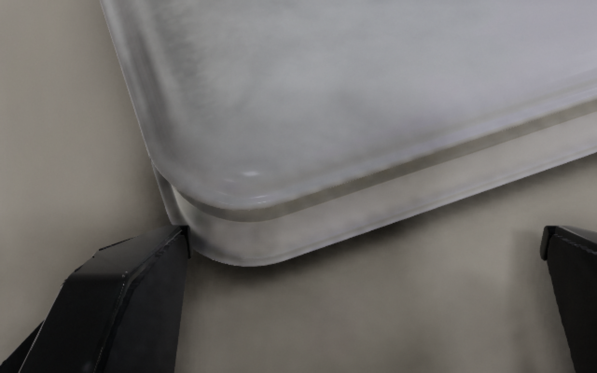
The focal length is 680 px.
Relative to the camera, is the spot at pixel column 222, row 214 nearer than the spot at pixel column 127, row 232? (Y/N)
Y
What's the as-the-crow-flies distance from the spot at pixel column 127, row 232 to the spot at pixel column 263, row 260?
2.9 cm
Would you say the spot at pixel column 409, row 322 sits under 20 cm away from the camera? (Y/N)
Y
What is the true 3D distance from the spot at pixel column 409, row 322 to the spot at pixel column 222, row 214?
3.7 cm
